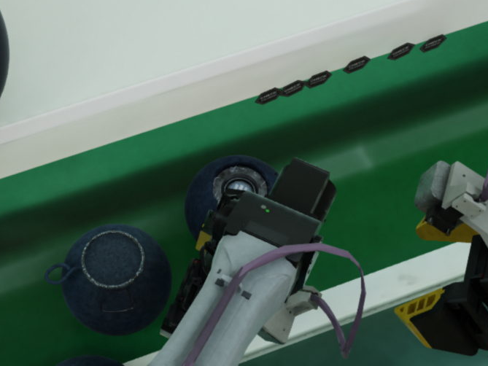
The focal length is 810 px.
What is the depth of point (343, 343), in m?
0.771
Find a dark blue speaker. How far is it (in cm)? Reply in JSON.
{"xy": [105, 259], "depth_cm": 91.1}
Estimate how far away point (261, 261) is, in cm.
60.7
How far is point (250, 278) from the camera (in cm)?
60.8
